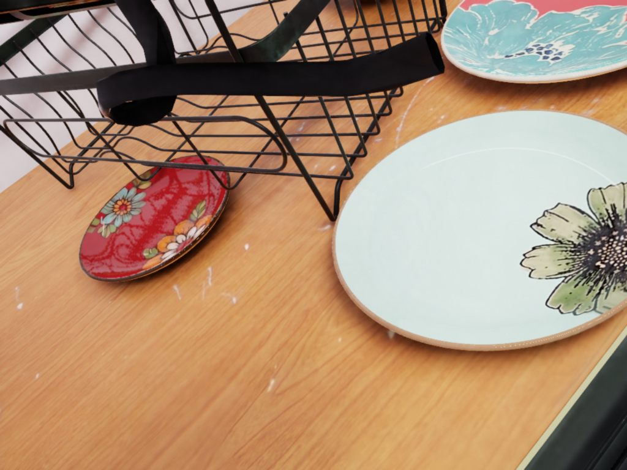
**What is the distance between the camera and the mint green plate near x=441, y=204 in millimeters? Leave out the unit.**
343

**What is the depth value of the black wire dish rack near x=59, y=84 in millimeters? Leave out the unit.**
386

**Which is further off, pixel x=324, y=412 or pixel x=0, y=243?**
pixel x=0, y=243

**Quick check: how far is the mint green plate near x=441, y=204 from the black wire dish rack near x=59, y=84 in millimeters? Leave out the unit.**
310

